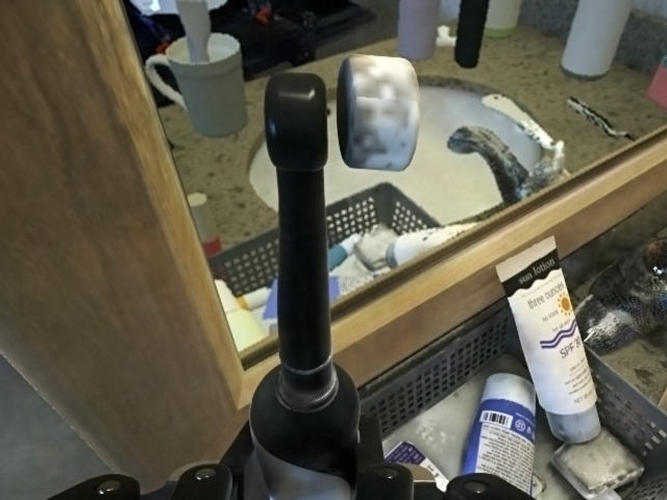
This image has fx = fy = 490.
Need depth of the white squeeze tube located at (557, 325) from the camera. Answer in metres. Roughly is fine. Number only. 0.33
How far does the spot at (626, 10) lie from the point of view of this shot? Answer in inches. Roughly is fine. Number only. 10
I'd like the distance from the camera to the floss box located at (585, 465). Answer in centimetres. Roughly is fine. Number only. 33
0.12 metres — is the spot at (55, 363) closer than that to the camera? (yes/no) No.
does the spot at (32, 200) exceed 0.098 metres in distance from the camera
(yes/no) Yes.
